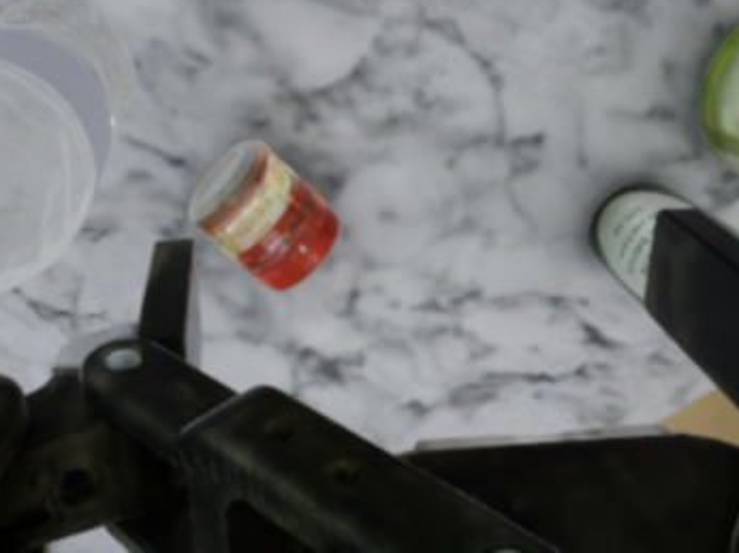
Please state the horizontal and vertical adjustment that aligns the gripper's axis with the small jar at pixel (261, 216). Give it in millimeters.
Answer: Shift 22 mm left and 62 mm down.
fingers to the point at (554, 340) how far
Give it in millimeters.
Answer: My estimate: 283 mm.
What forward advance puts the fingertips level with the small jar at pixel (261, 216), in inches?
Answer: Approximately 6.3 in.
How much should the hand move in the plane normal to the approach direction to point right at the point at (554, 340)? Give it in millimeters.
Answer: Move the gripper 126 mm right and 151 mm down.
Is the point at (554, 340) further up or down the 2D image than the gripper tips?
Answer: In the 2D image, the point at (554, 340) appears further down.
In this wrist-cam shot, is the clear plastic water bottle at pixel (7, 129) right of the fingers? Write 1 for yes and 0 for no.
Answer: 0
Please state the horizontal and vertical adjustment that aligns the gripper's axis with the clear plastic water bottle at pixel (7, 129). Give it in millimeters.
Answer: Move 88 mm left and 12 mm up.
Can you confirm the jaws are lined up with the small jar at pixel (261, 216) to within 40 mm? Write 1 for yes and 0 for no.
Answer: 0
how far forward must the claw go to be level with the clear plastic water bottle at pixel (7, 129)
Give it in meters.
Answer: That'd be 0.042 m.
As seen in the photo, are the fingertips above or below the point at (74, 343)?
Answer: The fingertips appear above the point at (74, 343) in the photo.
